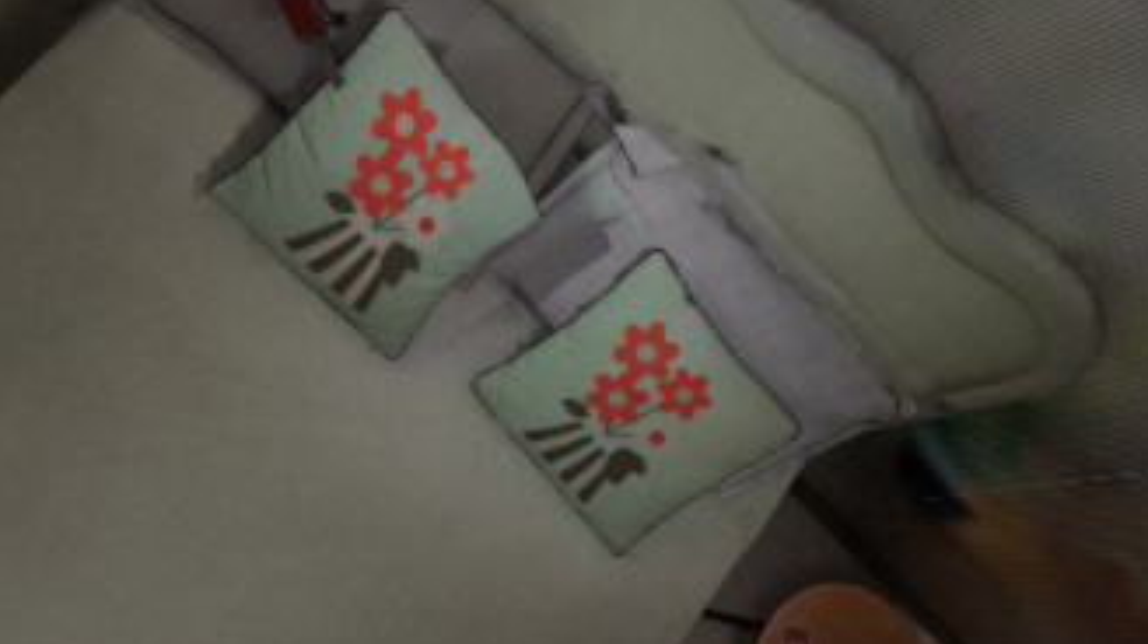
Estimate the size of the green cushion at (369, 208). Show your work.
Real size ≈ 39.0 cm
Edge pixels: (298, 279), (472, 108)
Size in pixels = √((472 − 298)² + (279 − 108)²) = 244 px
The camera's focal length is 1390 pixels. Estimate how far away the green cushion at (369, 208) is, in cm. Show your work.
Distance from the camera = focal length × real size / size in pixels = 1390 × 39.0 / 244 = 222.2 cm
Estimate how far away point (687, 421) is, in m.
2.359
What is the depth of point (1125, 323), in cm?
230.6
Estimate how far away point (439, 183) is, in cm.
219.3
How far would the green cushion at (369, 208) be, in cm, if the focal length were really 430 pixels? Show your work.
Distance from the camera = focal length × real size / size in pixels = 430 × 39.0 / 244 = 68.7 cm
